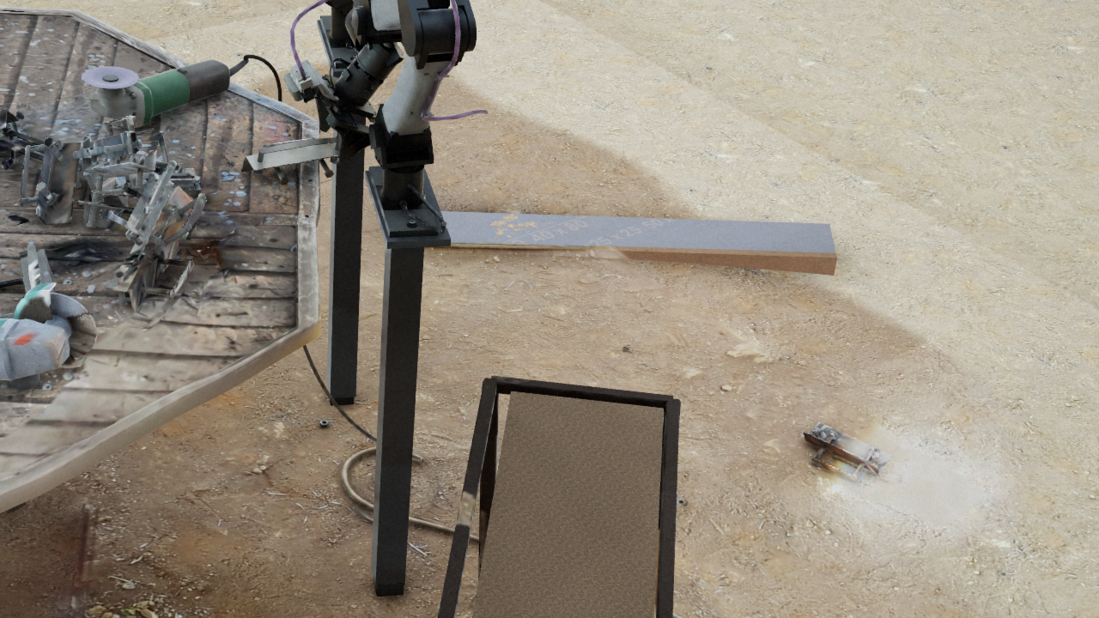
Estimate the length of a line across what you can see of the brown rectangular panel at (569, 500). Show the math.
Physical size: about 32.3 cm
Edge pixels: (461, 496), (676, 504)
Size in pixels = sqrt((676 - 461)^2 + (504 - 496)^2) = 215 px
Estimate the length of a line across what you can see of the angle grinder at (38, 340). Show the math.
Physical size: about 9.6 cm
Edge pixels: (14, 315), (66, 368)
Size in pixels = sqrt((66 - 14)^2 + (368 - 315)^2) = 74 px
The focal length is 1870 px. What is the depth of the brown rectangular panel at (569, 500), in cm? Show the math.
Distance from the camera = focal length * physical size / size in pixels = 1870 * 32.3 / 215 = 280.9 cm
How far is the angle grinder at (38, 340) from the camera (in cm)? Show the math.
Distance from the camera = focal length * physical size / size in pixels = 1870 * 9.6 / 74 = 242.6 cm
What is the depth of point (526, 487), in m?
2.807
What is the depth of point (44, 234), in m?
2.751
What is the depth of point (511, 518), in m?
2.739
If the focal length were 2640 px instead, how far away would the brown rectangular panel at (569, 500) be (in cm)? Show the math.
Distance from the camera = focal length * physical size / size in pixels = 2640 * 32.3 / 215 = 396.6 cm
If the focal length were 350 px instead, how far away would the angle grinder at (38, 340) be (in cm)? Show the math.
Distance from the camera = focal length * physical size / size in pixels = 350 * 9.6 / 74 = 45.4 cm
